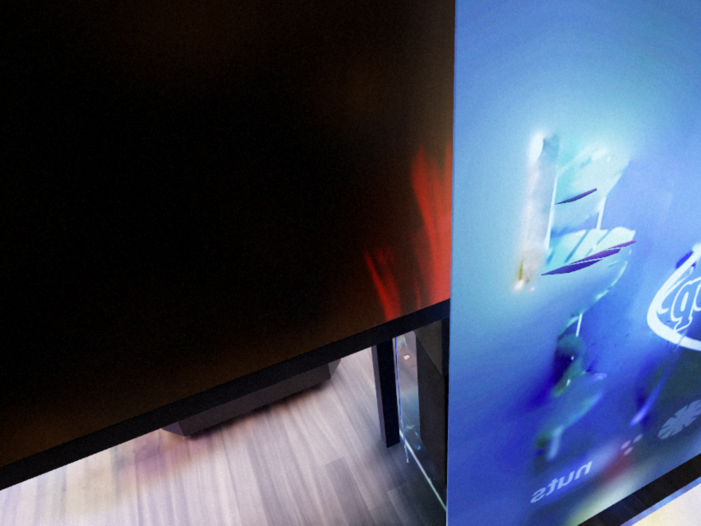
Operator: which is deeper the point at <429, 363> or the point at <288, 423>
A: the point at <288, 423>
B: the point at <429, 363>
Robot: A
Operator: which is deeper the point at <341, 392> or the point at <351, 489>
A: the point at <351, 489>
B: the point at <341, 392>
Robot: B
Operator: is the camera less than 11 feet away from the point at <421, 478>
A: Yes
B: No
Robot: A
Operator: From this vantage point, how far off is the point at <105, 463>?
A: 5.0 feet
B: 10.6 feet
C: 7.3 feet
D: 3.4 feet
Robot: A
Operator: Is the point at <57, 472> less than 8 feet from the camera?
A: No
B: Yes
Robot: B
